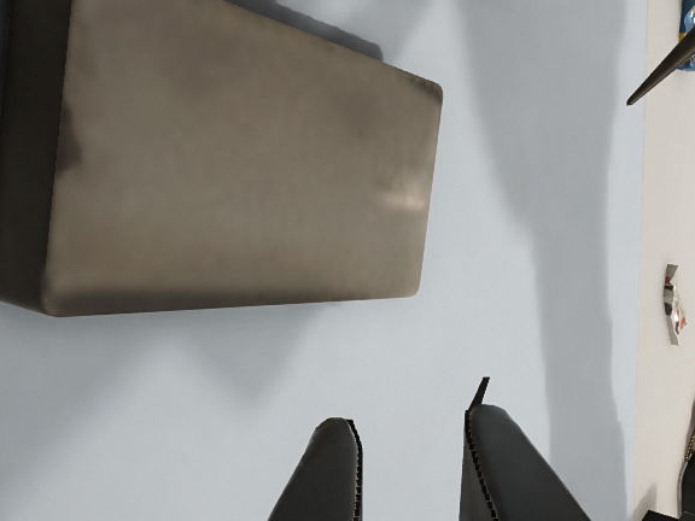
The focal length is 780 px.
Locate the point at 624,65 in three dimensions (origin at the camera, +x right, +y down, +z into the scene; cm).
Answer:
(11.7, -8.3, 32.6)

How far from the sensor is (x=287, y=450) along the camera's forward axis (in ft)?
0.606

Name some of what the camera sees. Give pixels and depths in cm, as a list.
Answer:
- crumpled wrapper (671, 306): 41.4 cm
- sharpening stone (286, 164): 14.7 cm

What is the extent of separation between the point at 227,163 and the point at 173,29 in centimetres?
2.4

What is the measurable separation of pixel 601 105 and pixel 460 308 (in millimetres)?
125

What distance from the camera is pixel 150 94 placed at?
0.121 m

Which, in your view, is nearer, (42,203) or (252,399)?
(42,203)

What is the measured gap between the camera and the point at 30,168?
11.5 centimetres

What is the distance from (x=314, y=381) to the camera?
0.189 m

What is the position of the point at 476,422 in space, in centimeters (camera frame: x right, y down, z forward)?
(1.3, 1.6, 7.6)

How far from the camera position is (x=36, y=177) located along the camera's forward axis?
114 mm

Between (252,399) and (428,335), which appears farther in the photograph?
(428,335)

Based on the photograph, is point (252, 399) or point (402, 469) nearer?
point (252, 399)

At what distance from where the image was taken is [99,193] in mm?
116

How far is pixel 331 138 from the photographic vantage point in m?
0.156

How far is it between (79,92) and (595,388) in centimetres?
29.1

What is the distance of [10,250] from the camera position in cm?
11.7

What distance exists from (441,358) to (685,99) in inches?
9.91
